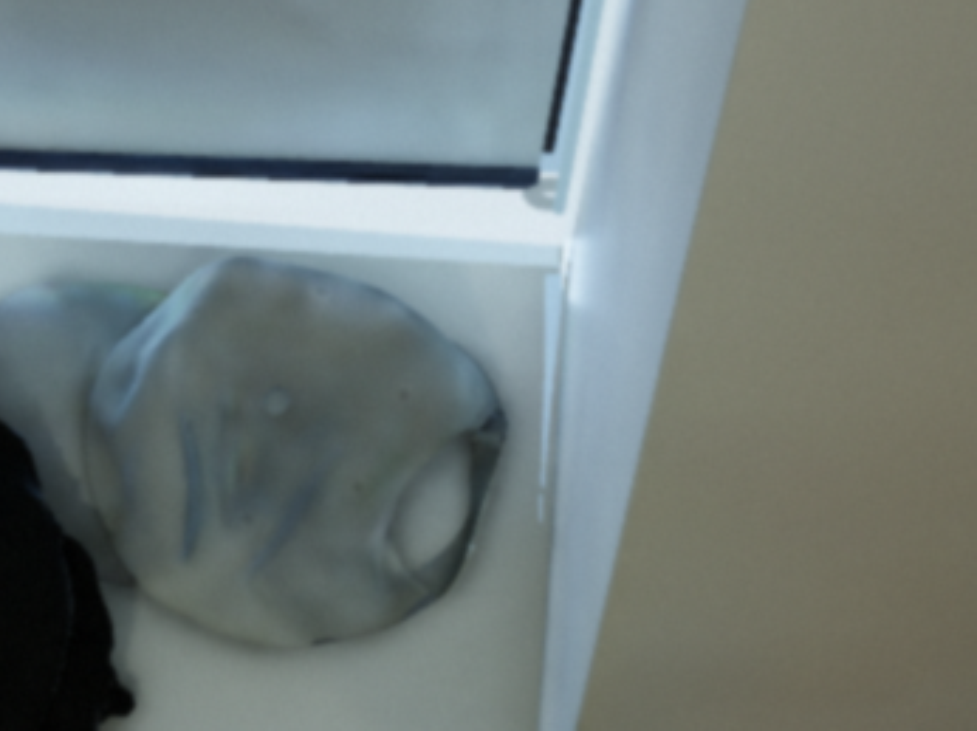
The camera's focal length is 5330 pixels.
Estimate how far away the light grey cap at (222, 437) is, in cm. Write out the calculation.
True size ≈ 18.6 cm
Endpoints: (166, 606), (281, 262)
Size in the image = √((281 − 166)² + (606 − 262)²) = 363 px
Depth = focal length × true size / size in the image = 5330 × 18.6 / 363 = 273.1 cm
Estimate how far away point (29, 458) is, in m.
2.73
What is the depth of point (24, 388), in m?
2.78
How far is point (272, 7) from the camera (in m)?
2.63
